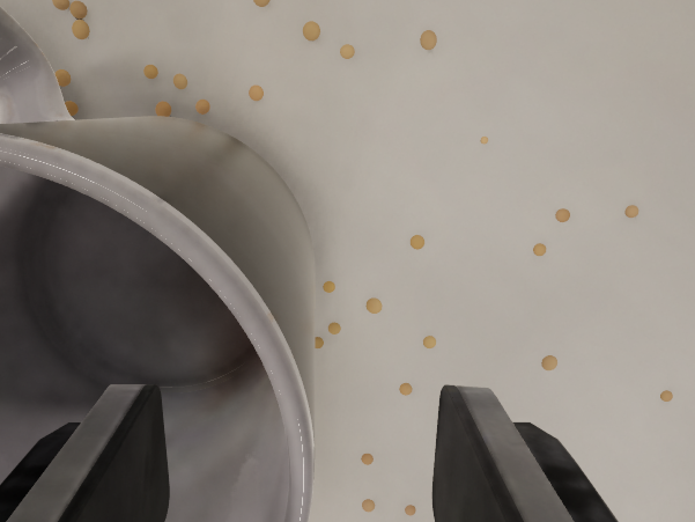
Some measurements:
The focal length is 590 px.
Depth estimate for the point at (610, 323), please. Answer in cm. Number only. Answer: 18.3
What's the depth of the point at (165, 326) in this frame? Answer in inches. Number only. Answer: 6.7
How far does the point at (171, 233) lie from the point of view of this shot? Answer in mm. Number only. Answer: 66
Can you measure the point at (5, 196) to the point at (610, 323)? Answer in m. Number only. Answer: 0.172
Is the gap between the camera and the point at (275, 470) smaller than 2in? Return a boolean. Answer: False
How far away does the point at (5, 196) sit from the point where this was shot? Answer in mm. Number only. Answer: 135
